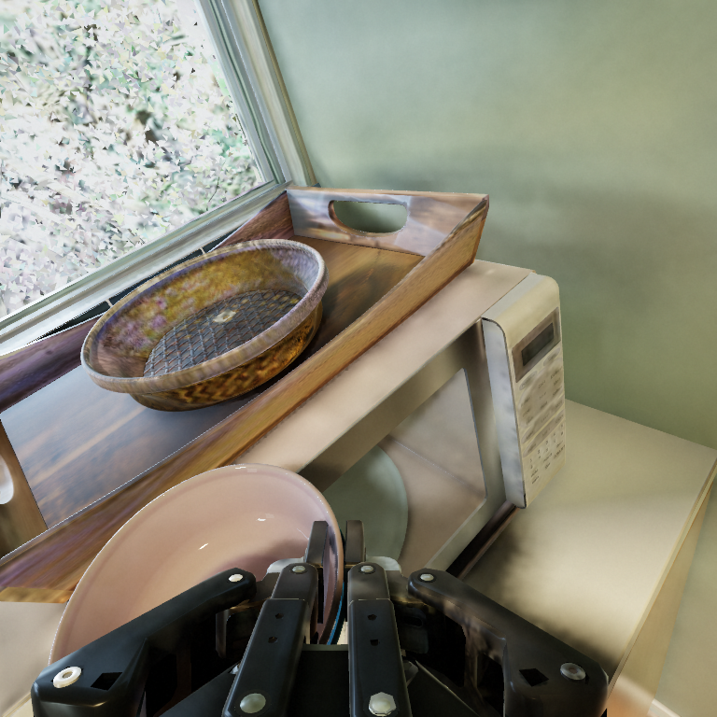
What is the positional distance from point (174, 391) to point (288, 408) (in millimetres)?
93

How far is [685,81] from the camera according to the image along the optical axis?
15.65 inches

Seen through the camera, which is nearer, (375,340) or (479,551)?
(375,340)

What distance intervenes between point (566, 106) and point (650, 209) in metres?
0.135

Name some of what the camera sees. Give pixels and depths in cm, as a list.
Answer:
- woven basket [133, 343]: 51.2 cm

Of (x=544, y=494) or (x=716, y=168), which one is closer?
(x=716, y=168)

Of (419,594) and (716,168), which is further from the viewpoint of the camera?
(716,168)

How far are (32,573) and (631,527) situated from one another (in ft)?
1.892

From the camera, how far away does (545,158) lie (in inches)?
20.50

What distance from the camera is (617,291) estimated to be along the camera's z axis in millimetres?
555

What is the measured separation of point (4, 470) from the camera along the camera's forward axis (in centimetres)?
40.2

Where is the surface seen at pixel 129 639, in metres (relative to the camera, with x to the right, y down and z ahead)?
(-0.057, 0.069, 0.116)

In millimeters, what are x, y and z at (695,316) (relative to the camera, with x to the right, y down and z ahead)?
(366, -45, 508)

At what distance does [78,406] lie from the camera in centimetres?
47.9

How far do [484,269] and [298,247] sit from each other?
0.202 m

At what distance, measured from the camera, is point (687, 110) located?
408mm

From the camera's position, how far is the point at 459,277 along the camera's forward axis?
1.623ft

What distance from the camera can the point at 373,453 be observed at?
25.58 inches
